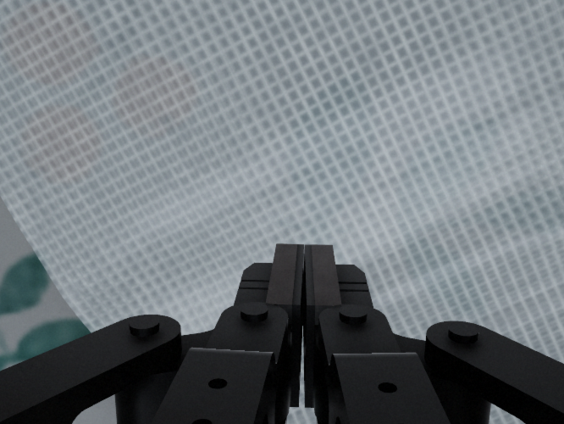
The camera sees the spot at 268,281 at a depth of six inches.
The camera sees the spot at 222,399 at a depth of three inches.
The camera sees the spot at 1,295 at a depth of seven inches.
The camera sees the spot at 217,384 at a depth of three inches.
